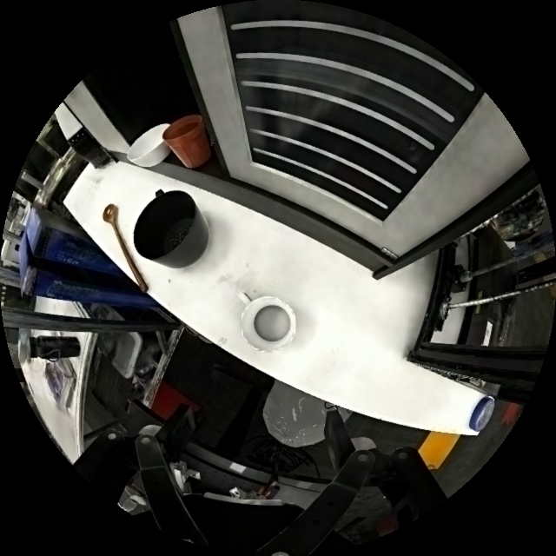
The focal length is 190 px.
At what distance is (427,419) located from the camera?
0.244m

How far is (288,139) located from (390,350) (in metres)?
0.357

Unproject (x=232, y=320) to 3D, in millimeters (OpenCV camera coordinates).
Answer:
(-77, 71, 311)

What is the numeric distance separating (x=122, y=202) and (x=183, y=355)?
3.504 feet

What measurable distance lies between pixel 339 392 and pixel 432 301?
0.240 meters

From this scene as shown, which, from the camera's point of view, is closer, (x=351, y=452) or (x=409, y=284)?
(x=351, y=452)

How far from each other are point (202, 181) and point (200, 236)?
0.139 metres

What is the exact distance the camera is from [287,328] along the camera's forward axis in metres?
0.301

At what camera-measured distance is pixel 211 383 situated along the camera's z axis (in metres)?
1.083

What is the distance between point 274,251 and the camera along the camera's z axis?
13.18 inches

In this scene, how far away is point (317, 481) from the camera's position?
0.946ft

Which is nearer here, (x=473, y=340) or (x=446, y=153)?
(x=446, y=153)

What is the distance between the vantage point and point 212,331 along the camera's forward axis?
12.11 inches

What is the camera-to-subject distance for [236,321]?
12.21 inches

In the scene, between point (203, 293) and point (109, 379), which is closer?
point (203, 293)

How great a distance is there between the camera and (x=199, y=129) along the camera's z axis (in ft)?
0.726

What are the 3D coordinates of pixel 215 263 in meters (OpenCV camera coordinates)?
(-0.114, -0.026, 0.334)
